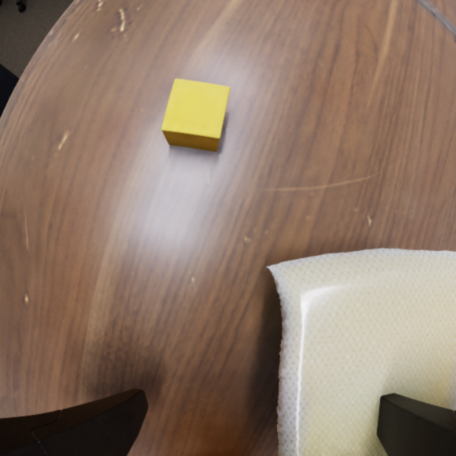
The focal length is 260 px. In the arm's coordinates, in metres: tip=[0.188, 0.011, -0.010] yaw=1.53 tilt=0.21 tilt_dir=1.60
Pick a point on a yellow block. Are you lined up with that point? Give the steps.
Yellow block: pixel (190, 99)
Spot straight below the gripper: (237, 341)
Gap right in the picture ≈ -0.023 m
Gap up in the picture ≈ 0.117 m
Picture right, in the arm's axes = (cos(yaw), sin(yaw)) = (cos(1.53), sin(1.53)) = (0.041, 0.999)
Picture up, in the arm's axes = (-sin(yaw), cos(yaw)) = (-0.999, 0.041)
Move = gap right × picture right + gap up × picture up = -0.023 × (0.041, 0.999) + 0.117 × (-0.999, 0.041) = (-0.118, -0.018) m
Goal = tip + move = (0.188, 0.011) + (-0.118, -0.018) = (0.070, -0.007) m
Length of the move = √((-0.118)² + (-0.018)²) = 0.119 m
Lined up (within 0.02 m)? 0.119 ≥ 0.02, so no
